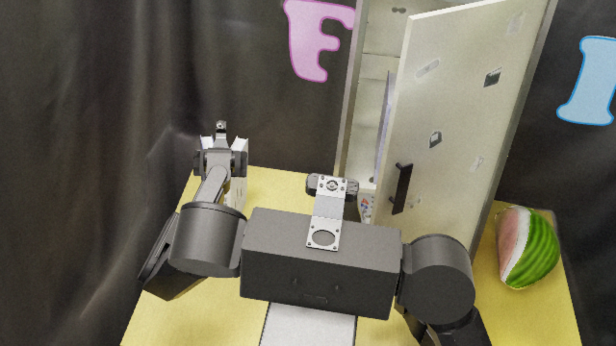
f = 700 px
<question>pixel (x=225, y=167) or pixel (x=185, y=253) nearer to camera</question>
<answer>pixel (x=185, y=253)</answer>
<question>Relative to the camera, is pixel (x=220, y=166) nearer than pixel (x=293, y=259)? (yes/no)</question>
<answer>no</answer>
<question>How far from the camera would you say pixel (x=346, y=291) is? Round it.</question>
<answer>116 centimetres</answer>
<question>What's the spatial distance between pixel (x=346, y=291) and pixel (x=220, y=166)? Round it.</question>
<answer>59 centimetres</answer>
<question>Estimate the true distance between pixel (x=185, y=253) and pixel (x=293, y=259). Round it.</question>
<answer>18 centimetres</answer>
<question>the depth at pixel (x=233, y=267)? Round it.</question>
<answer>117 centimetres</answer>
